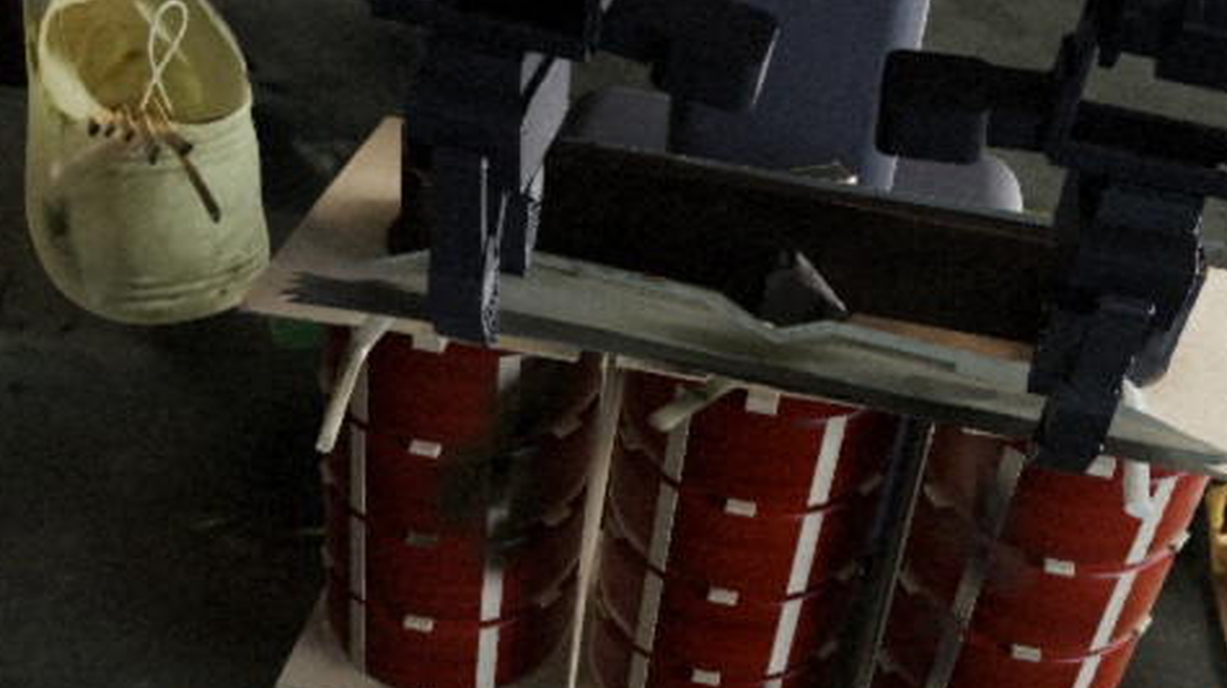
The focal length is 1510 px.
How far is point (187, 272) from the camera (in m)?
1.492
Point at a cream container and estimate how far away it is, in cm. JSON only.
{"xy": [164, 195], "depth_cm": 144.2}
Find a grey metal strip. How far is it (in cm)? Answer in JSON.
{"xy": [713, 340], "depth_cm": 76.3}
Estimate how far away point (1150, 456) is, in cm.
76.3
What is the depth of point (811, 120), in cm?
112.8
